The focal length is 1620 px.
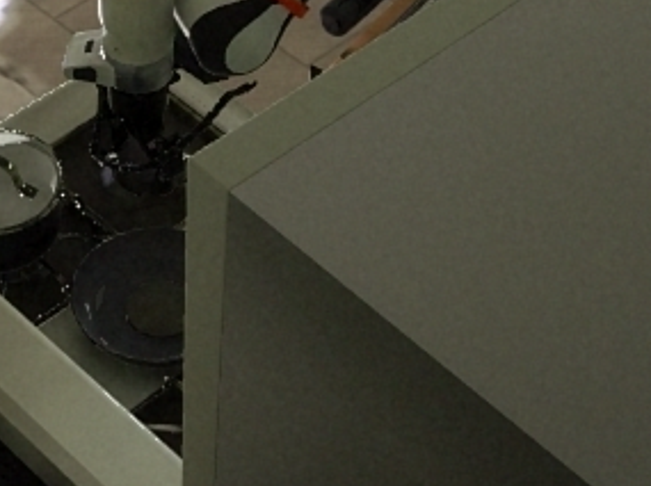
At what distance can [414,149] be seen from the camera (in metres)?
1.03

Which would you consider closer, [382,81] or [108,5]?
[382,81]

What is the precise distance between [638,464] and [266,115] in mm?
328

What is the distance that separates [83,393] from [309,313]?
57.9 centimetres

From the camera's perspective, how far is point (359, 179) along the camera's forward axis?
1.01 meters

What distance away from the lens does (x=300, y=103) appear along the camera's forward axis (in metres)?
1.05

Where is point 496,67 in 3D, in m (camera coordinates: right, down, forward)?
(0.112, -0.115, 1.086)

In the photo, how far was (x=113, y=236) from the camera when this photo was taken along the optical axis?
197.2cm

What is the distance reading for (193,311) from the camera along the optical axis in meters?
1.11

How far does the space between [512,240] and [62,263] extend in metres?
1.12

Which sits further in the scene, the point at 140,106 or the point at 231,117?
the point at 231,117

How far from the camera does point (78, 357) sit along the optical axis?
1892 mm

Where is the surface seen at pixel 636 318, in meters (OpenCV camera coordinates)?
(0.180, 0.044, 0.952)

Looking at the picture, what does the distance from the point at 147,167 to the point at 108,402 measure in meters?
0.53

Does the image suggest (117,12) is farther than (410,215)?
Yes

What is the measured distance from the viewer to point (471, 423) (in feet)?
3.04

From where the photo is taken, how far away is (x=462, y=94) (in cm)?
106.6
